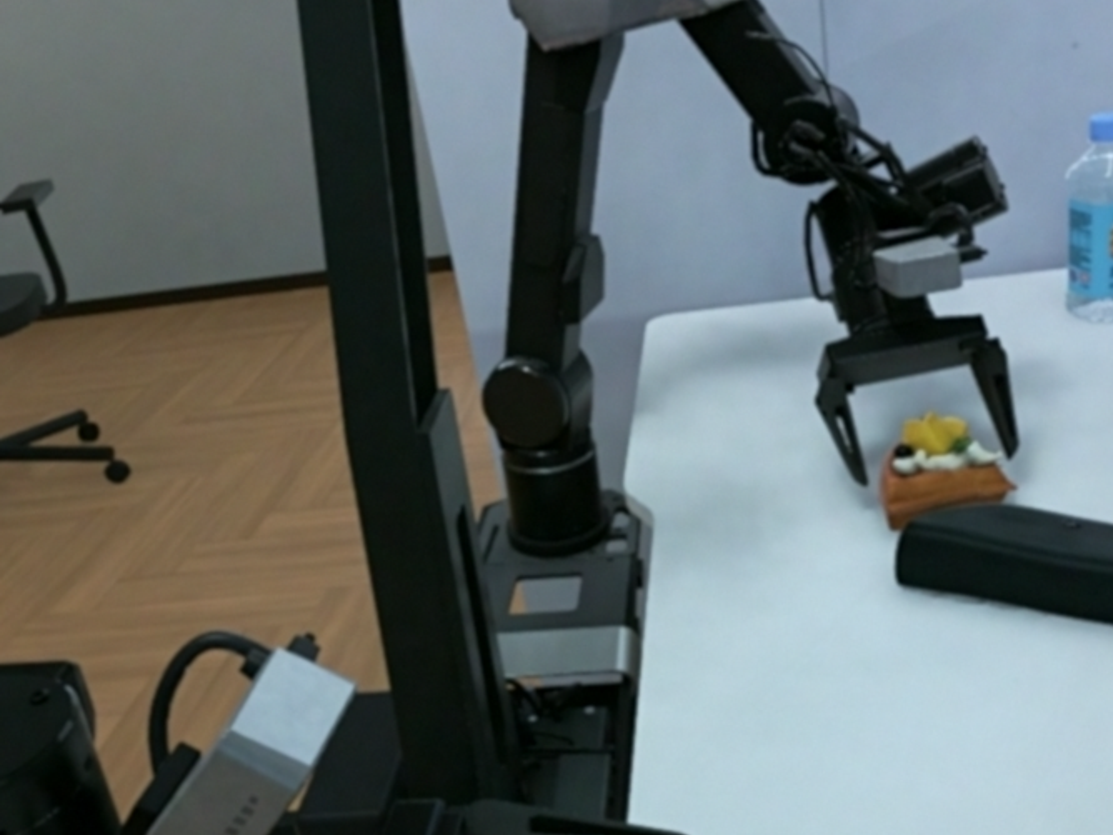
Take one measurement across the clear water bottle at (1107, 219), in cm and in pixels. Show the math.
Actual size ≈ 15.3 cm
Edge pixels: (1106, 323), (1109, 141)
Size in the image = √((1109 − 1106)² + (323 − 141)²) = 182 px
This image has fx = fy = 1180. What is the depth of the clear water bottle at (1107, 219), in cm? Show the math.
Distance = focal length × actual size / size in the image = 1180 × 15.3 / 182 = 99.2 cm
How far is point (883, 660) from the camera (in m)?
0.631
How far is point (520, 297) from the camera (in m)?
0.896
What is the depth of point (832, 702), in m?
0.605
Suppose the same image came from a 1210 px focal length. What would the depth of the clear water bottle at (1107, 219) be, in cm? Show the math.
Distance = focal length × actual size / size in the image = 1210 × 15.3 / 182 = 101.7 cm
